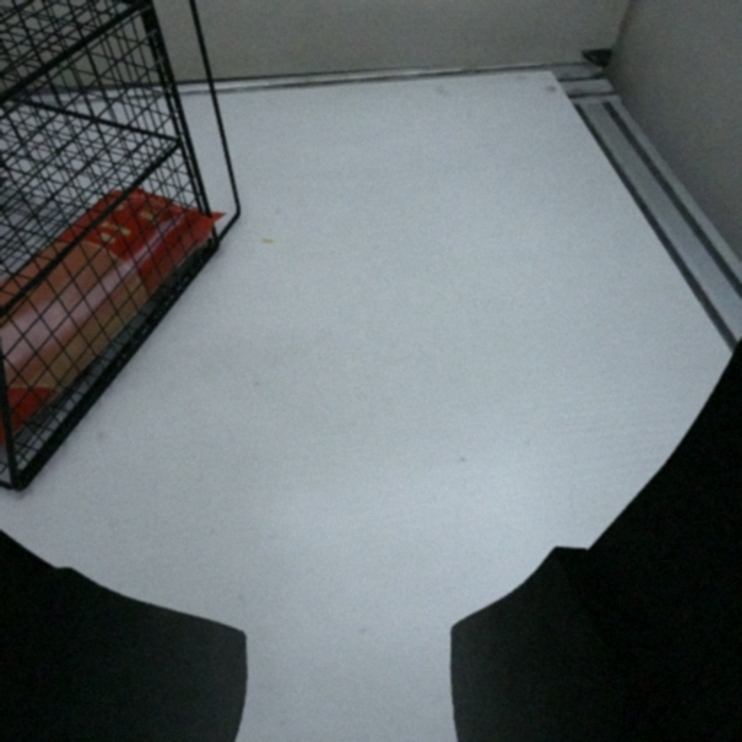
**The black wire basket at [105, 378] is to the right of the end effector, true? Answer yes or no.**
no

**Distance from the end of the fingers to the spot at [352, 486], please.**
7.6 inches

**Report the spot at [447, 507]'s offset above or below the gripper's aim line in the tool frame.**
down 2.7 inches

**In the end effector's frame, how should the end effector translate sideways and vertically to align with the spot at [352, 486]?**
left 0.2 inches, down 2.4 inches

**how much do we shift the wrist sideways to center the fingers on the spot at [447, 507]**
right 1.7 inches

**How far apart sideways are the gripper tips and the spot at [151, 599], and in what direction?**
left 3.8 inches

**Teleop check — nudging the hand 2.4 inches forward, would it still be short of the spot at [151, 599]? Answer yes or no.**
yes

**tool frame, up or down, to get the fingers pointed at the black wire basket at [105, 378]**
down

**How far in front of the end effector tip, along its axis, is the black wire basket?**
8.9 inches

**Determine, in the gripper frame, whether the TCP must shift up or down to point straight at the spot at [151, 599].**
down

